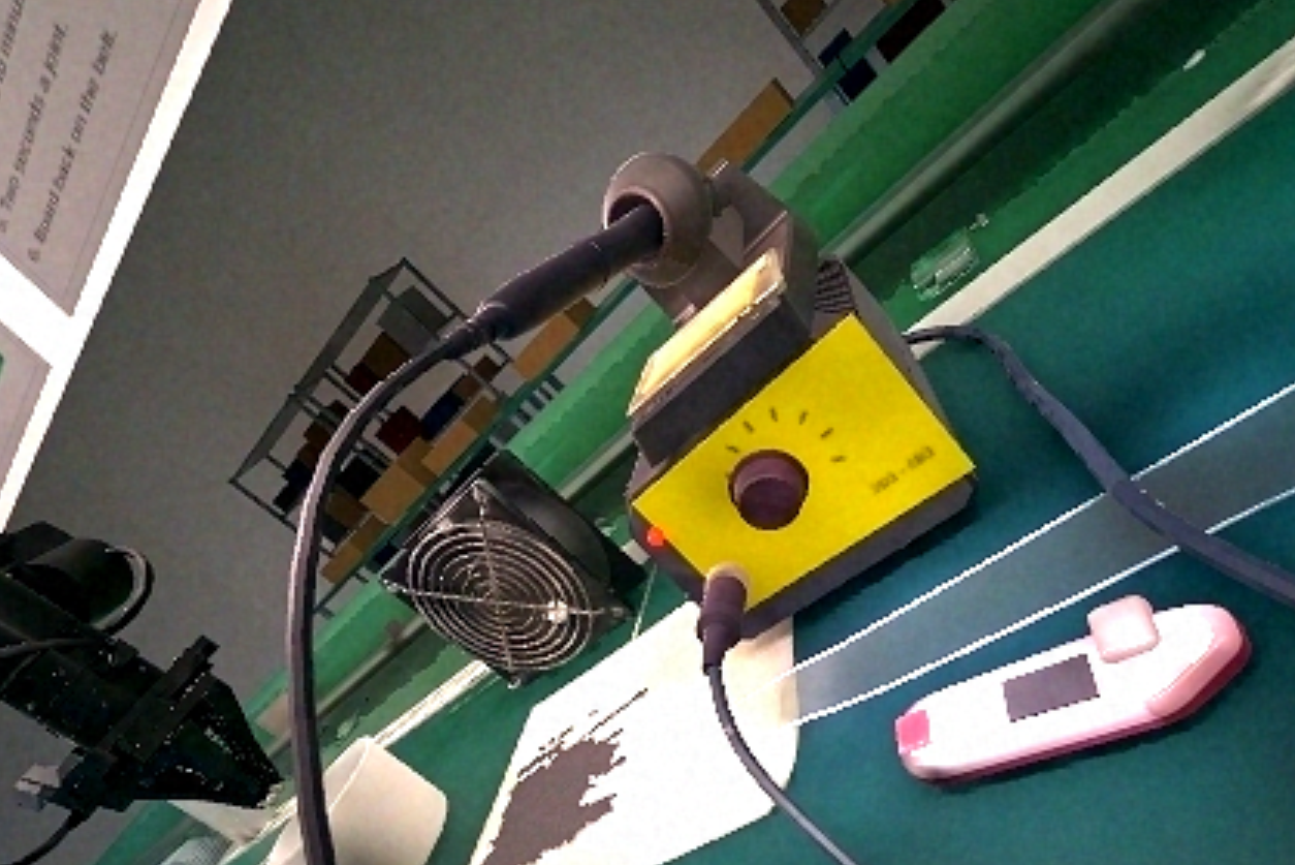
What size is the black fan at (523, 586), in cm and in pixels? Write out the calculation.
Real size ≈ 12.6 cm
Edge pixels: (437, 510), (589, 644)
Apparent size = √((589 − 437)² + (644 − 510)²) = 203 px
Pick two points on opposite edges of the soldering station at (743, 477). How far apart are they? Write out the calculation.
Real size ≈ 13.6 cm
Edge pixels: (639, 545), (920, 363)
Apparent size = √((920 − 639)² + (545 − 363)²) = 335 px
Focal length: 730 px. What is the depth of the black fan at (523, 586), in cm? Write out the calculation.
Distance = focal length × real size / apparent size = 730 × 12.6 / 203 = 45.3 cm
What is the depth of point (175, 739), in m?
0.42
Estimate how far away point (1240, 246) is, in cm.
25.3
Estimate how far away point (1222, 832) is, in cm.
14.0
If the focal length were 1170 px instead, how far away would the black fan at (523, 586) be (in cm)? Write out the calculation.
Distance = focal length × real size / apparent size = 1170 × 12.6 / 203 = 72.6 cm
